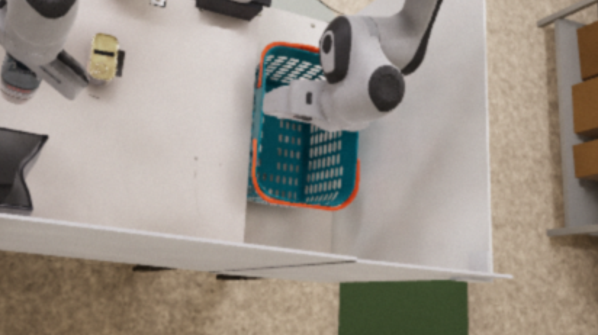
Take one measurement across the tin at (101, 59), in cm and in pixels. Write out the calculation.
True size ≈ 10.9 cm
Endpoints: (100, 85), (104, 33)
Size in the image = sqrt((104 - 100)^2 + (85 - 33)^2) = 52 px
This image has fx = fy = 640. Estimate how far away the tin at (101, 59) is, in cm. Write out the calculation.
Distance = focal length * true size / size in the image = 640 * 10.9 / 52 = 134.2 cm
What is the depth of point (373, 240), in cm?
149.3
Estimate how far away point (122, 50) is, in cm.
140.2
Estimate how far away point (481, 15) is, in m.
1.279
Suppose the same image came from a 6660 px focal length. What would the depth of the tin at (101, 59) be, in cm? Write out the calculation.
Distance = focal length * true size / size in the image = 6660 * 10.9 / 52 = 1396.0 cm
